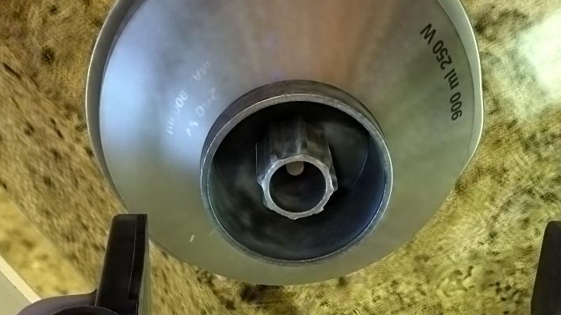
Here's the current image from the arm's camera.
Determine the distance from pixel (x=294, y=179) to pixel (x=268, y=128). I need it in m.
roughly 0.018 metres
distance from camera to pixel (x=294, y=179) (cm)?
Looks like 27.1 centimetres.
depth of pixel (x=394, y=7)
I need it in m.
I'd estimate 0.265 metres.
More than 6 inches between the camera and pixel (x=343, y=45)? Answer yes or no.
yes
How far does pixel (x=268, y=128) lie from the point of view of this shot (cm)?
Depth: 27.0 centimetres.
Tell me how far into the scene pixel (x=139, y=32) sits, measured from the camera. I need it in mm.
I'd say 268 millimetres.
